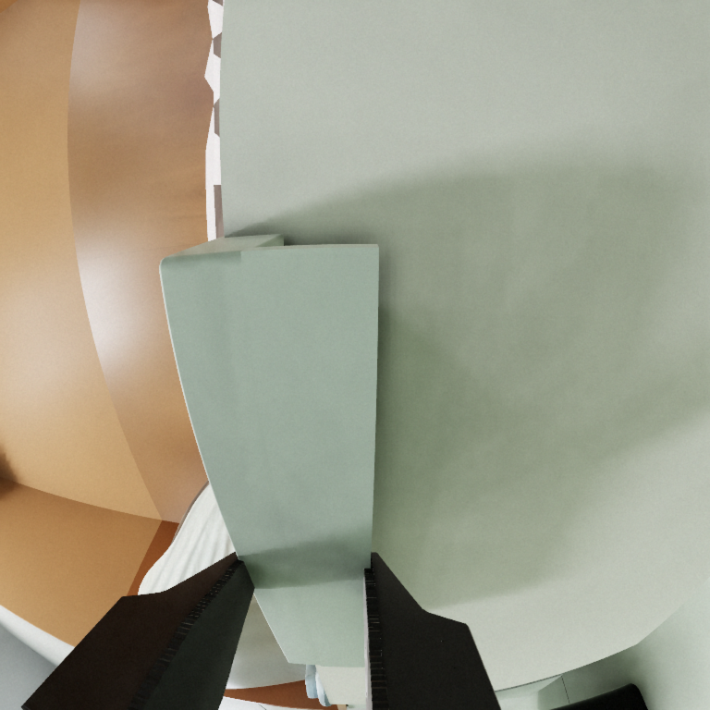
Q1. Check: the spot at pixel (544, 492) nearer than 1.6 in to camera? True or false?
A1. false

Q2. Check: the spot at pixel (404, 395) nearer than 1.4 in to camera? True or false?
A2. false

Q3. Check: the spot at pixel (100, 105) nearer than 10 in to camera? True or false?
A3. false

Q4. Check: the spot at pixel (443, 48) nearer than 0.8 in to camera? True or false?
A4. false

